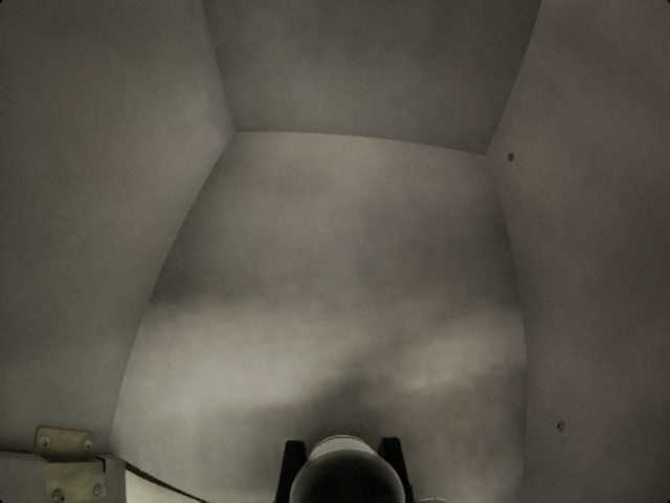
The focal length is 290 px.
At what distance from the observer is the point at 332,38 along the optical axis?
163mm

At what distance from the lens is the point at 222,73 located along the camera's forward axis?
0.639ft

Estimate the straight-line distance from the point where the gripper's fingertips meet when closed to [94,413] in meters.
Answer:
0.14

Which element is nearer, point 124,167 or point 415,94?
point 124,167

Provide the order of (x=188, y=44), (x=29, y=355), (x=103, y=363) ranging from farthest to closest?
(x=188, y=44), (x=103, y=363), (x=29, y=355)

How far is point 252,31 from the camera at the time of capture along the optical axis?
0.532 feet

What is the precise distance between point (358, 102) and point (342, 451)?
22.6cm

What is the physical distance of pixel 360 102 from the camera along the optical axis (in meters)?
0.21

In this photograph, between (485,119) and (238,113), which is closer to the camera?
(485,119)

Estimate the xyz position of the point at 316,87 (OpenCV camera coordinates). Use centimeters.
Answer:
(-1.4, -12.9, 20.1)

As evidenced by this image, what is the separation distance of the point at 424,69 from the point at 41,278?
0.26 meters

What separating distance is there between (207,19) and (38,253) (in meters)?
0.19

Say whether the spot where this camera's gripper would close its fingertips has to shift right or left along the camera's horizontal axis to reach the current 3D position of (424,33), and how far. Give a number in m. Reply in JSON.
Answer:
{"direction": "right", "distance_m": 0.057}

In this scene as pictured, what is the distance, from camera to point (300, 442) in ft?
0.28

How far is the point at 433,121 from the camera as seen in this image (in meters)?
0.21

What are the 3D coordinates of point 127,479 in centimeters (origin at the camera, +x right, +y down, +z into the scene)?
(-61.8, 67.7, 49.8)

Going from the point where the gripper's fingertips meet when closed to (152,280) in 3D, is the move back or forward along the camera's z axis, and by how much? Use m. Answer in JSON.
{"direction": "forward", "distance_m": 0.071}

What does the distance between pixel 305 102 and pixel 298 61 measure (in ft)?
0.12

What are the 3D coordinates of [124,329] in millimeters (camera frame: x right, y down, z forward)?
(-125, 46, 134)

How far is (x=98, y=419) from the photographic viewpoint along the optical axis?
0.10m

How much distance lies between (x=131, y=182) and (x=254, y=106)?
135 millimetres

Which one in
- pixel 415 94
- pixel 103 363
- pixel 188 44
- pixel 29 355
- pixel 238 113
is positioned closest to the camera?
pixel 29 355

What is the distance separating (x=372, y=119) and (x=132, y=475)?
103.3 cm

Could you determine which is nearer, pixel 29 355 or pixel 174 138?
pixel 29 355

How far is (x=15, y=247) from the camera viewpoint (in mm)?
62

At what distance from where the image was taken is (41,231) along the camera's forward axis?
0.247 ft

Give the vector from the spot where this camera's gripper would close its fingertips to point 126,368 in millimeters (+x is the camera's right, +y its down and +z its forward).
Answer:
(-132, -4, 43)
